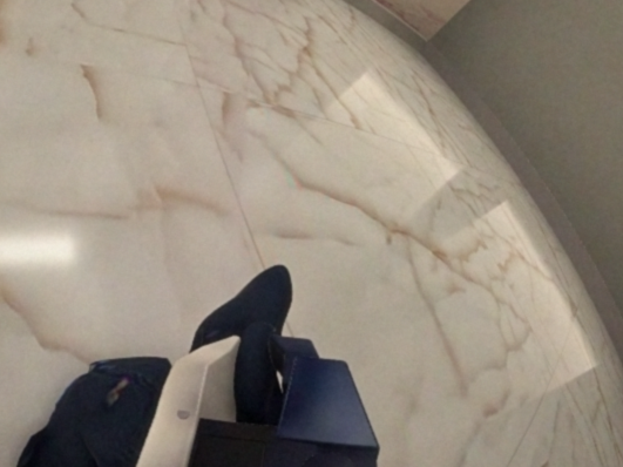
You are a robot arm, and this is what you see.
Hey, which is nearer the camera, the surface at x=299, y=401 or the surface at x=99, y=18?
Answer: surface at x=299, y=401
Tell me how far into the scene the surface at x=48, y=70 sits, measured from the camera. (Unit: m) Digits only.
Answer: 0.286
Between the surface at x=202, y=54 and the surface at x=48, y=70, how far is it in m? Digits only.
Answer: 0.242
The surface at x=520, y=370 is how far from the camera in m? Digits only.
Answer: 0.540
Give me the depth of the surface at x=471, y=342. (Unit: m) Digits only.
Answer: 0.487
